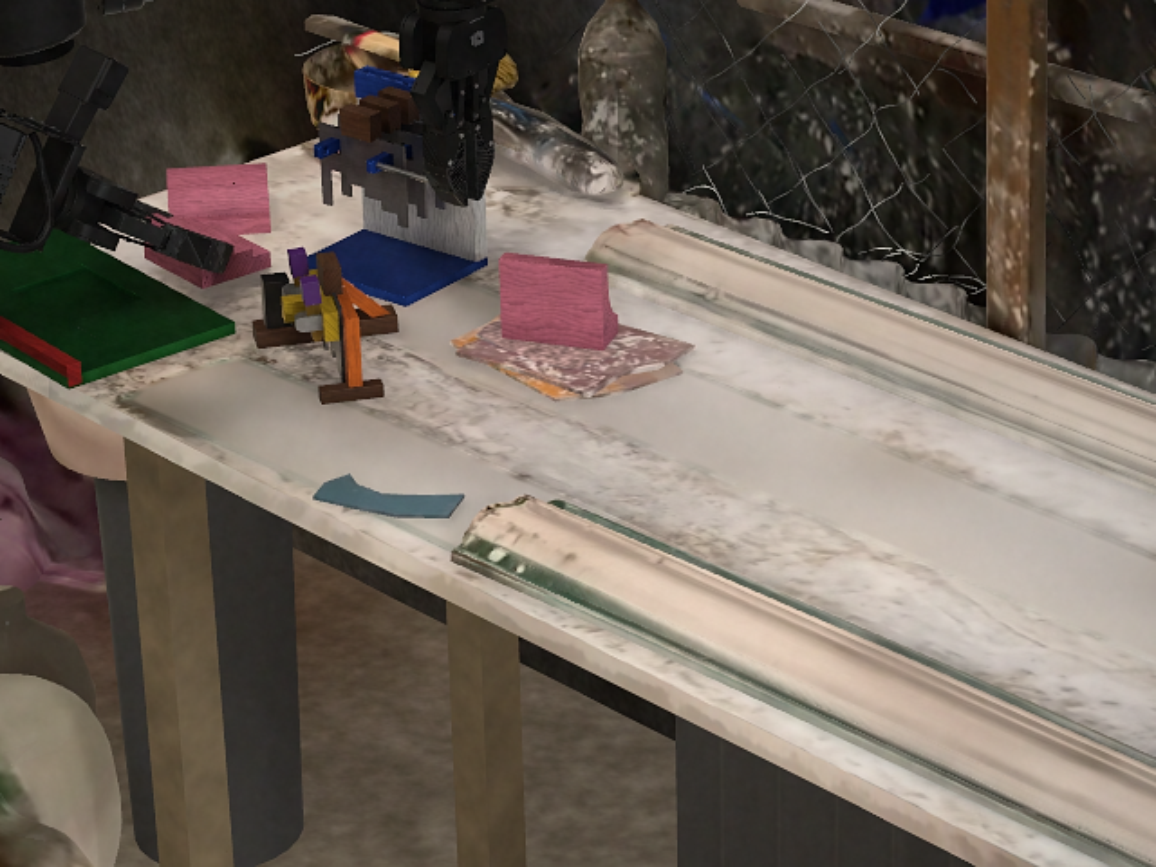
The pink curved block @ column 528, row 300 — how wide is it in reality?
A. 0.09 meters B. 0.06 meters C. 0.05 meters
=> A. 0.09 meters
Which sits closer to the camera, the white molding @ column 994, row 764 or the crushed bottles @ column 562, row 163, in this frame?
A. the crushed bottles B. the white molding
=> B. the white molding
